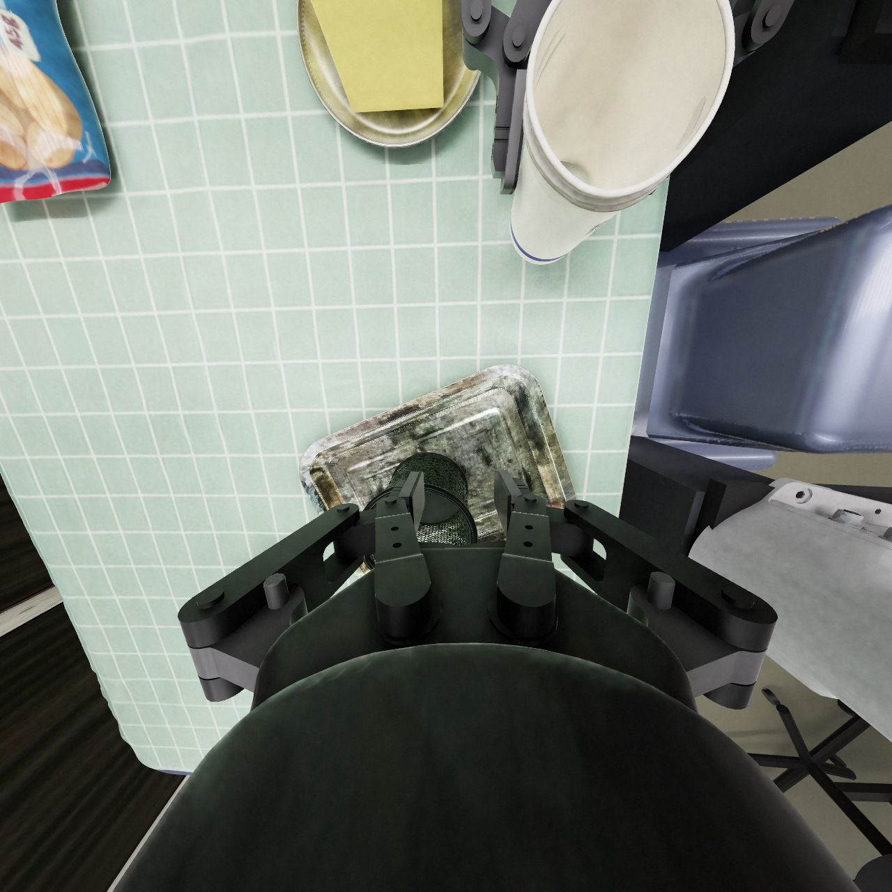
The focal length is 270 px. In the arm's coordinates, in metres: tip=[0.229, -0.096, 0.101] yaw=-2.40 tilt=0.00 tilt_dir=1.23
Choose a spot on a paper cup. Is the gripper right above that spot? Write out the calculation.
Paper cup: at (626, 51)
Going straight down, the gripper lands at: (457, 439)
Offset right in the image ≈ 0.076 m
Offset up in the image ≈ 0.197 m
Image right, in the arm's axes = (cos(yaw), sin(yaw)) = (cos(-2.40), sin(-2.40)) = (-0.737, -0.675)
Image up, in the arm's axes = (-sin(yaw), cos(yaw)) = (0.675, -0.737)
Move = offset right · image right + offset up · image up = 0.076 · (-0.737, -0.675) + 0.197 · (0.675, -0.737) = (0.077, -0.196) m
Goal = tip + move = (0.229, -0.096) + (0.077, -0.196) = (0.306, -0.292) m
Distance to move = √(0.077² + (-0.196)²) = 0.211 m
Lined up (within 0.02 m)? 0.211 ≥ 0.02, so no
